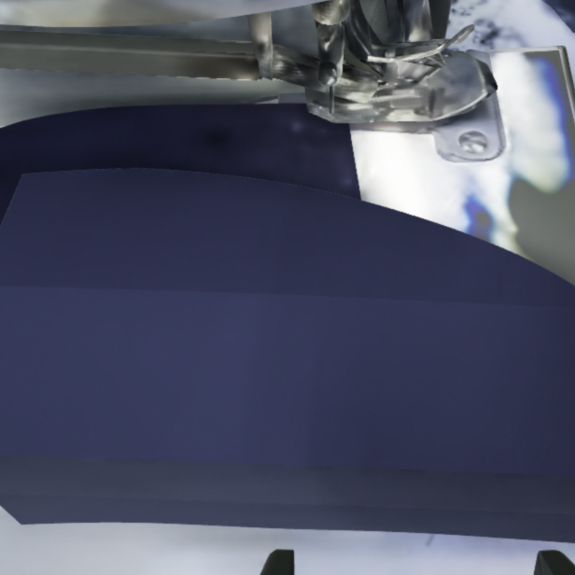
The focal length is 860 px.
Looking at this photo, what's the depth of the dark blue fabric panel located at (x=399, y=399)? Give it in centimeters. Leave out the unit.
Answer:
19.2
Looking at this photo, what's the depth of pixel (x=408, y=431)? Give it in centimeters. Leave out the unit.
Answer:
18.9
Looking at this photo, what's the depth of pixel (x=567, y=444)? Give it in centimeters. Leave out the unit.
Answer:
18.7
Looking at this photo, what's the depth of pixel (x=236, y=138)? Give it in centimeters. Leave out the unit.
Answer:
23.1
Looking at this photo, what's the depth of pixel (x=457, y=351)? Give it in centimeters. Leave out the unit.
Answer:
19.5
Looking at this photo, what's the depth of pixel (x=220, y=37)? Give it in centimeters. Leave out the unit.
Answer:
22.2
